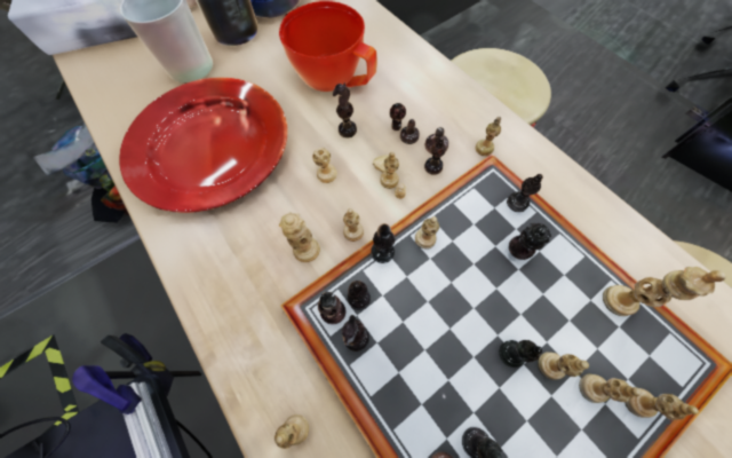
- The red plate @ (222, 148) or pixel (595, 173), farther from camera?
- Pixel (595, 173).
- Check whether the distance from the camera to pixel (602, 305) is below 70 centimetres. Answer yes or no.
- Yes.
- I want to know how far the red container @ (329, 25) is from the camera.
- 57 centimetres.
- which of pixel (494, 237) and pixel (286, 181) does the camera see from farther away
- Pixel (286, 181).
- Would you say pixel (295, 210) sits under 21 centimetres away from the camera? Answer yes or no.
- No.
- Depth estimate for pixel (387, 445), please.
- 34 centimetres.
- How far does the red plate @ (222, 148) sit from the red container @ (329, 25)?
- 29 centimetres.
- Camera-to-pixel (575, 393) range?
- 35 centimetres.
